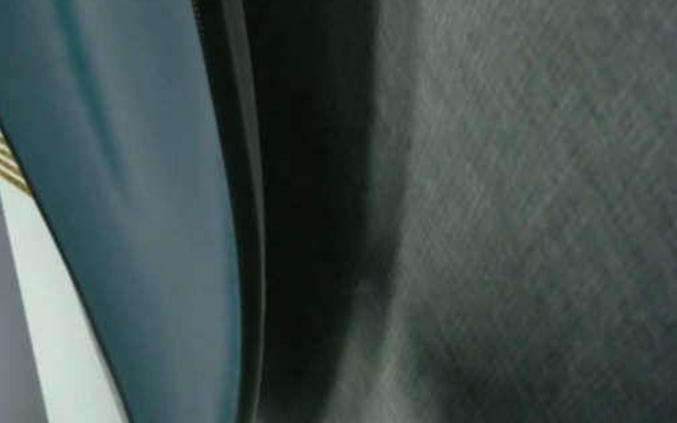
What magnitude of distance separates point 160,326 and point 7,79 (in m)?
0.10

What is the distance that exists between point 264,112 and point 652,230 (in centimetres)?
9.1

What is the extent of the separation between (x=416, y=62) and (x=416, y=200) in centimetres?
1.8

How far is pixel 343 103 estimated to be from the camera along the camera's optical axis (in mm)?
144

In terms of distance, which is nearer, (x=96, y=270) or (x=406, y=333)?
(x=406, y=333)

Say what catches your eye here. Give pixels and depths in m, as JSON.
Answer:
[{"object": "teal square plate", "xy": [114, 123], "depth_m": 0.223}]

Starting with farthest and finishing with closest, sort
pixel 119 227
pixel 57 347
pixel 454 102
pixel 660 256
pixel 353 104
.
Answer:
1. pixel 57 347
2. pixel 119 227
3. pixel 353 104
4. pixel 454 102
5. pixel 660 256

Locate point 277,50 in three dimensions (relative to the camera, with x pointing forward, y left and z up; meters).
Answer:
(0.161, 0.009, 0.024)

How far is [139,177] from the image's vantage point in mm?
217

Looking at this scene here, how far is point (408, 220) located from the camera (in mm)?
136

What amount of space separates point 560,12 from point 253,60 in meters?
0.08

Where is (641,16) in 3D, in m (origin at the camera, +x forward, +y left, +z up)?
(0.087, -0.024, 0.015)

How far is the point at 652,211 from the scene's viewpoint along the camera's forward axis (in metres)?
0.09

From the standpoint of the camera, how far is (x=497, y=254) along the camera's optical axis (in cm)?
11.8

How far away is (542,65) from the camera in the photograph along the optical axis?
0.10 meters

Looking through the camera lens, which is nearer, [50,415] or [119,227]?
[119,227]

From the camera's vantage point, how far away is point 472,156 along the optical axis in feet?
0.39

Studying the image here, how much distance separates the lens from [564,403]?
0.11 meters
